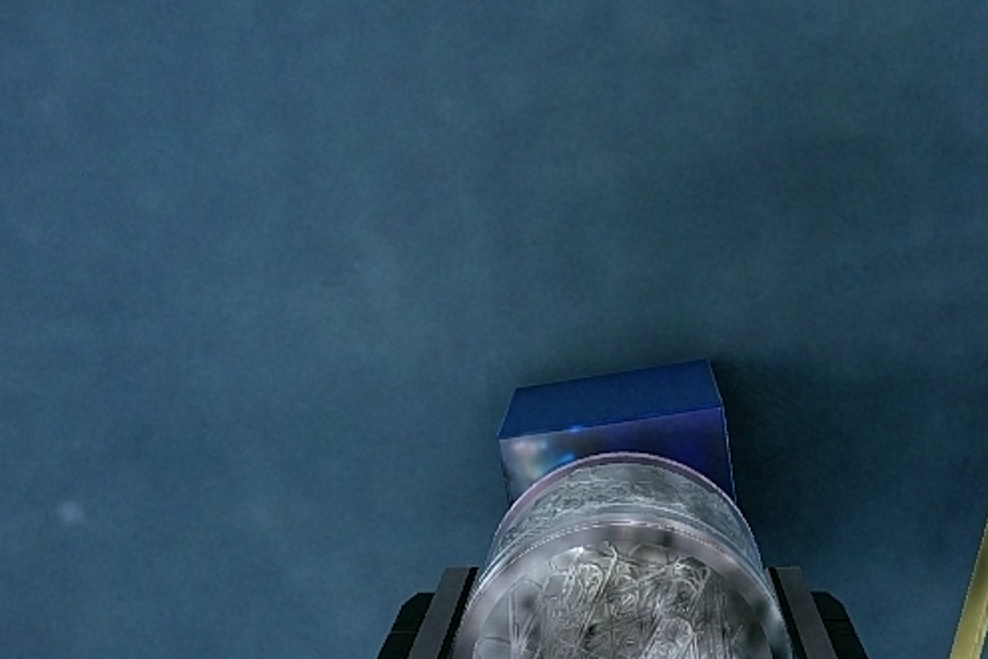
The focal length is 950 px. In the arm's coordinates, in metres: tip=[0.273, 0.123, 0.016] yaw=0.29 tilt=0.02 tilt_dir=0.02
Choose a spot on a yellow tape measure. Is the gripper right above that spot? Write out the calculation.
Yellow tape measure: at (985, 570)
Spot straight below the gripper: (623, 602)
Error right in the image: about 0.085 m
Error up in the image: about -0.005 m, ignoring height (the point only appears above the landing spot because of the viewpoint)
Image right, in the arm's axes = (cos(yaw), sin(yaw)) = (cos(0.29), sin(0.29)) = (0.958, 0.286)
Image up, in the arm's axes = (-sin(yaw), cos(yaw)) = (-0.286, 0.958)
Move = error right * image right + error up * image up = 0.085 * (0.958, 0.286) + (-0.005) * (-0.286, 0.958) = (0.083, 0.020) m
New position = tip + move = (0.273, 0.123) + (0.083, 0.020) = (0.356, 0.143) m
Length of the move = sqrt(0.083^2 + 0.020^2) = 0.085 m
Lined up (within 0.02 m)? 0.085 >= 0.02, so no
